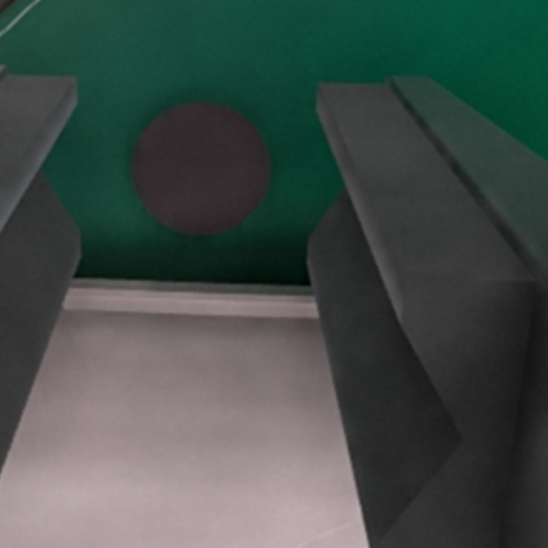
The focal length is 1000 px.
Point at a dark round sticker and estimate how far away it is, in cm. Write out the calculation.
Location: (228, 167)
Endpoints: (131, 168), (271, 168)
Apparent size = 271 - 131 = 140 px
True size ≈ 1.8 cm
Distance = focal length · true size / apparent size = 1000 · 1.8 / 140 = 12.9 cm
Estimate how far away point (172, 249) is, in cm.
13.3
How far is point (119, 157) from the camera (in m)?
0.128
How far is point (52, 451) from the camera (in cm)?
11.2
